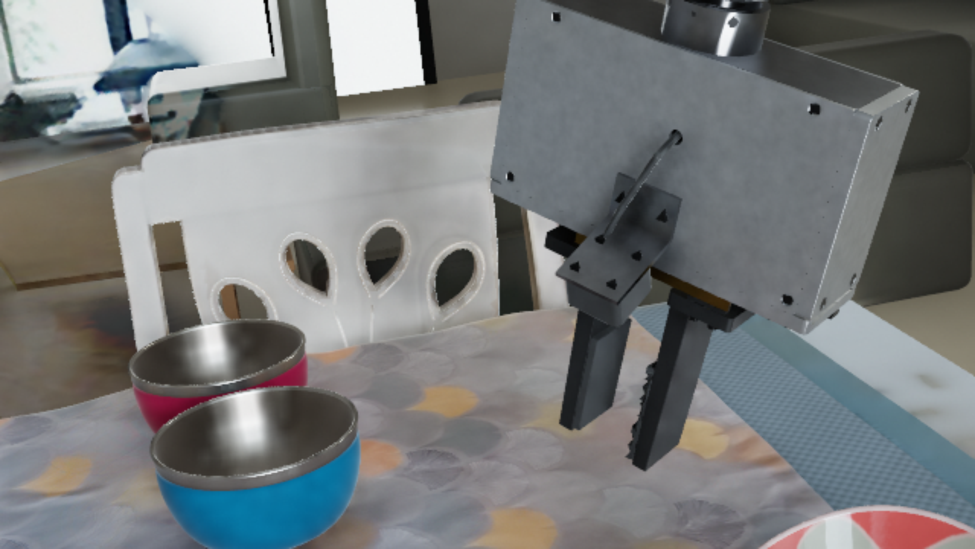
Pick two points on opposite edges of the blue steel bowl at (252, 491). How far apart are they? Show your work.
Actual size ≈ 11.5 cm
Edges: (155, 467), (359, 467)
Size in the image = 359 - 155 = 204 px
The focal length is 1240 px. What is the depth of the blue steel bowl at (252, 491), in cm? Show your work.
Depth = focal length · actual size / size in the image = 1240 · 11.5 / 204 = 69.9 cm
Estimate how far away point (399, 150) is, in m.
1.101
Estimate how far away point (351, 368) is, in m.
0.971
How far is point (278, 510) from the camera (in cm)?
68.9
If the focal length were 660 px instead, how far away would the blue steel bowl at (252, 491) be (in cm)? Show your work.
Depth = focal length · actual size / size in the image = 660 · 11.5 / 204 = 37.2 cm
